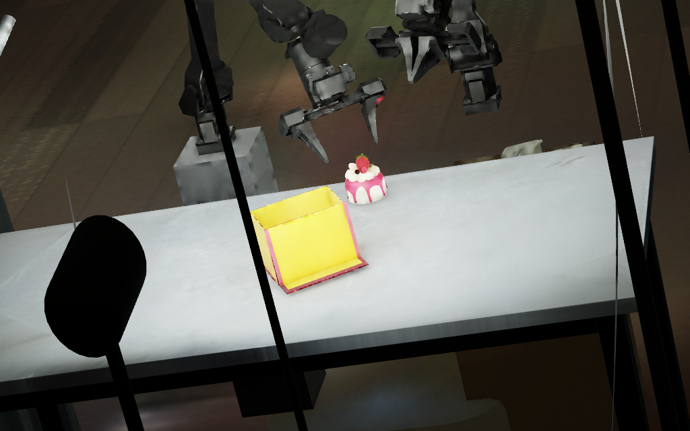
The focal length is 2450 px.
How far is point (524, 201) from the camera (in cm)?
391.8
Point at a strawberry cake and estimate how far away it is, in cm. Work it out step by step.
Pixel: (357, 184)
Opposite edges: (355, 157), (371, 202)
Apparent size = sqrt((371 - 355)**2 + (202 - 157)**2) = 48 px
Physical size ~ 8.4 cm
Distance from the camera = focal length * physical size / apparent size = 2450 * 8.4 / 48 = 428.8 cm
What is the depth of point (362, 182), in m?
4.051
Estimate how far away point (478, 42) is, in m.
3.965
